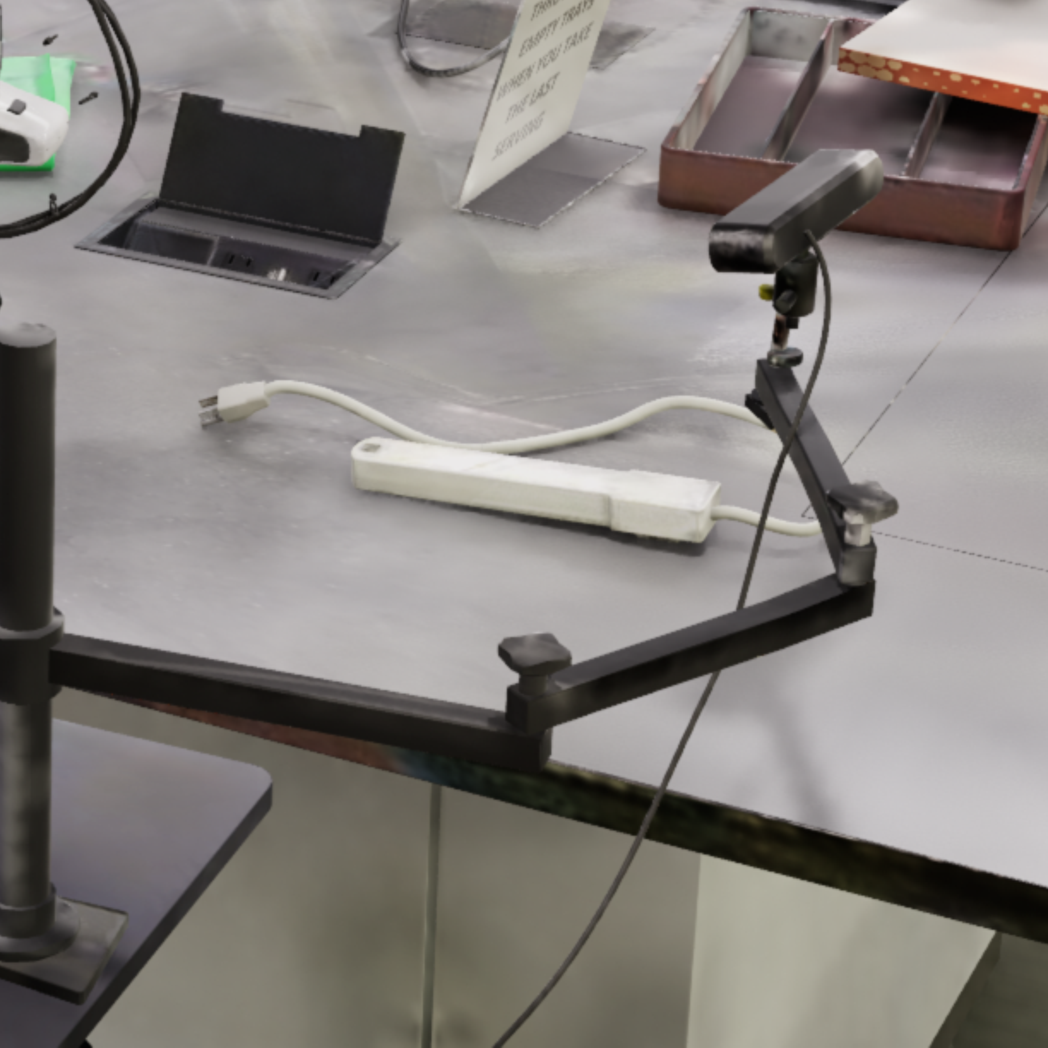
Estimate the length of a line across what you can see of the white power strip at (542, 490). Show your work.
Actual size ~ 25.6 cm
Endpoints: (351, 463), (710, 514)
Apparent size = sqrt((710 - 351)**2 + (514 - 463)**2) = 363 px
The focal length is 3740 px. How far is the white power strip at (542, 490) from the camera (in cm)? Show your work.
Depth = focal length * actual size / apparent size = 3740 * 25.6 / 363 = 263.8 cm
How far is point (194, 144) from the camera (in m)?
3.059
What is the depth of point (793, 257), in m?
2.143
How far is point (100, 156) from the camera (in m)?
3.152
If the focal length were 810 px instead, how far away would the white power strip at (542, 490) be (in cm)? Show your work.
Depth = focal length * actual size / apparent size = 810 * 25.6 / 363 = 57.1 cm
